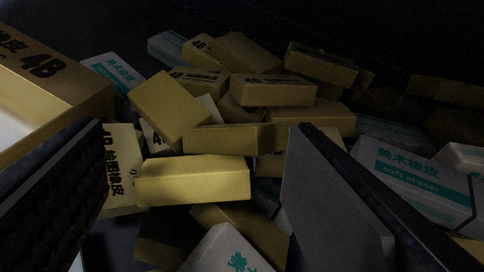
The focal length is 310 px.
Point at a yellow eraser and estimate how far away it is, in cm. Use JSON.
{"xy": [212, 178], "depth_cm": 9.8}
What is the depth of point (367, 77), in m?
0.182
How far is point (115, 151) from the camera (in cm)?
12.3
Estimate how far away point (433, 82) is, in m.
0.150
